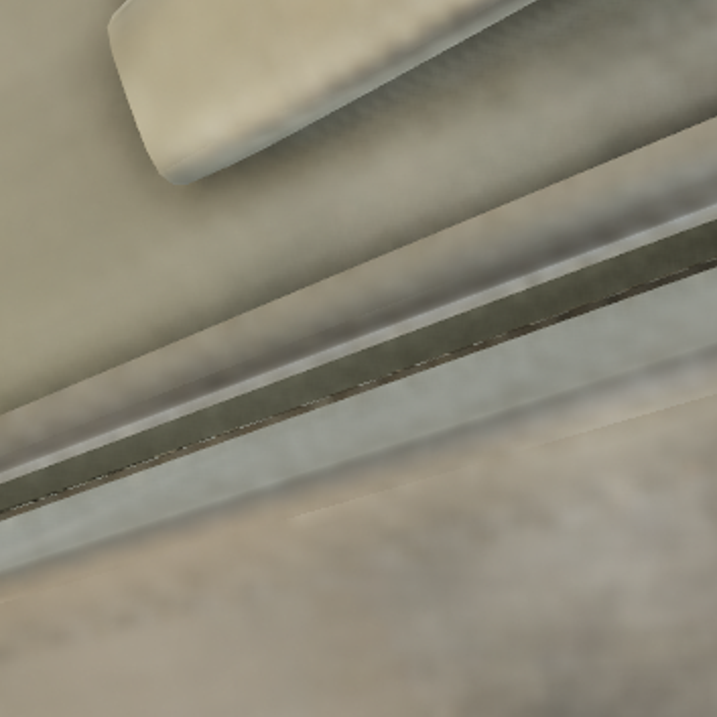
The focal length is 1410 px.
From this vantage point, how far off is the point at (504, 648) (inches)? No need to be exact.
Somewhere near 5 in.
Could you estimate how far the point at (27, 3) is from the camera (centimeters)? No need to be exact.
Depth: 19 cm.
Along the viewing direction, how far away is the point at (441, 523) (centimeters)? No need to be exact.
It's about 13 cm away.
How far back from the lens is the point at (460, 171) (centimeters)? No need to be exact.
Somewhere near 17 cm.
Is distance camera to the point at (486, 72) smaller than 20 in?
Yes.
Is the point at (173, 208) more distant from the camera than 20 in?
No.
